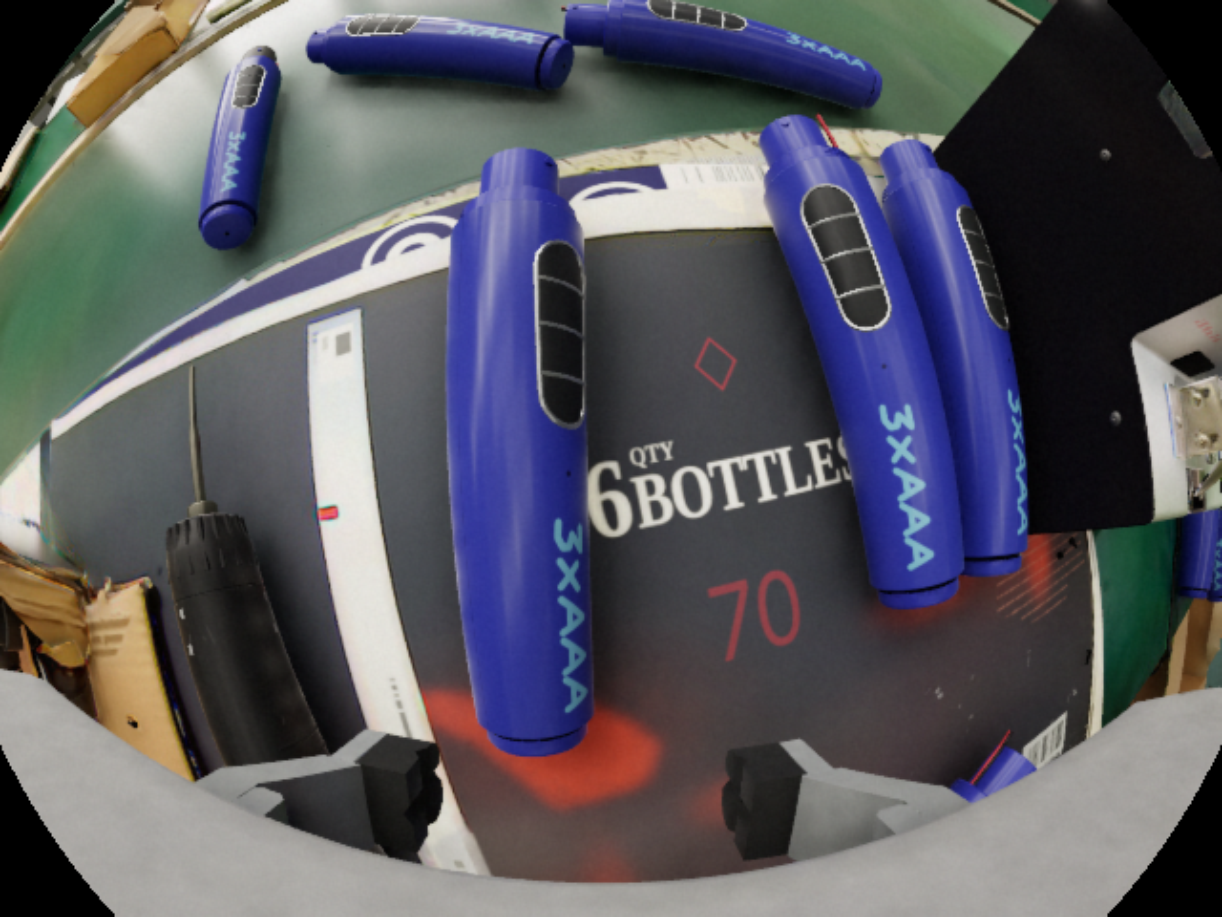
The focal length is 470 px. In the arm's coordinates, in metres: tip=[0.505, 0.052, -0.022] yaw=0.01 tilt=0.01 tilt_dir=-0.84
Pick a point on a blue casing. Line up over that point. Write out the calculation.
Blue casing: at (472, 63)
Going straight down, the gripper lands at: (584, 725)
Error right in the picture ≈ -0.064 m
Error up in the picture ≈ 0.262 m
Picture right, in the arm's axes = (cos(yaw), sin(yaw)) = (cos(0.01), sin(0.01)) = (1.000, 0.010)
Picture up, in the arm's axes = (-sin(yaw), cos(yaw)) = (-0.010, 1.000)
Move = error right × picture right + error up × picture up = -0.064 × (1.000, 0.010) + 0.262 × (-0.010, 1.000) = (-0.067, 0.261) m
Target = tip + move = (0.505, 0.052) + (-0.067, 0.261) = (0.438, 0.313) m
Distance to move = √((-0.067)² + 0.261²) = 0.269 m
Lined up before the move (within 0.02 m)? 0.269 ≥ 0.02, so no
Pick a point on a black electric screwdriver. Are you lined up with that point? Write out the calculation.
Black electric screwdriver: at (224, 608)
Going straight down, the gripper lands at: (584, 725)
Error right in the picture ≈ -0.107 m
Error up in the picture ≈ 0.020 m
Picture right, in the arm's axes = (cos(yaw), sin(yaw)) = (cos(0.01), sin(0.01)) = (1.000, 0.010)
Picture up, in the arm's axes = (-sin(yaw), cos(yaw)) = (-0.010, 1.000)
Move = error right × picture right + error up × picture up = -0.107 × (1.000, 0.010) + 0.020 × (-0.010, 1.000) = (-0.107, 0.019) m
Target = tip + move = (0.505, 0.052) + (-0.107, 0.019) = (0.398, 0.071) m
Distance to move = √((-0.107)² + 0.019²) = 0.109 m
Lined up (within 0.02 m)? 0.109 ≥ 0.02, so no
